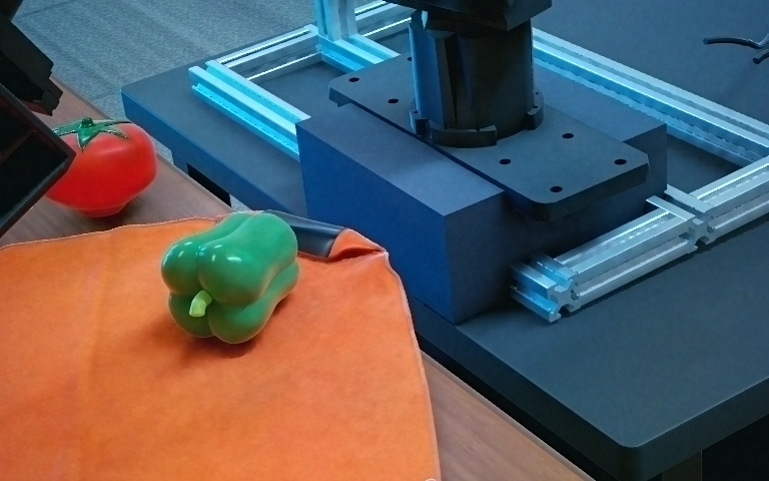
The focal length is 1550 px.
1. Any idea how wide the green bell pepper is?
approximately 60 mm
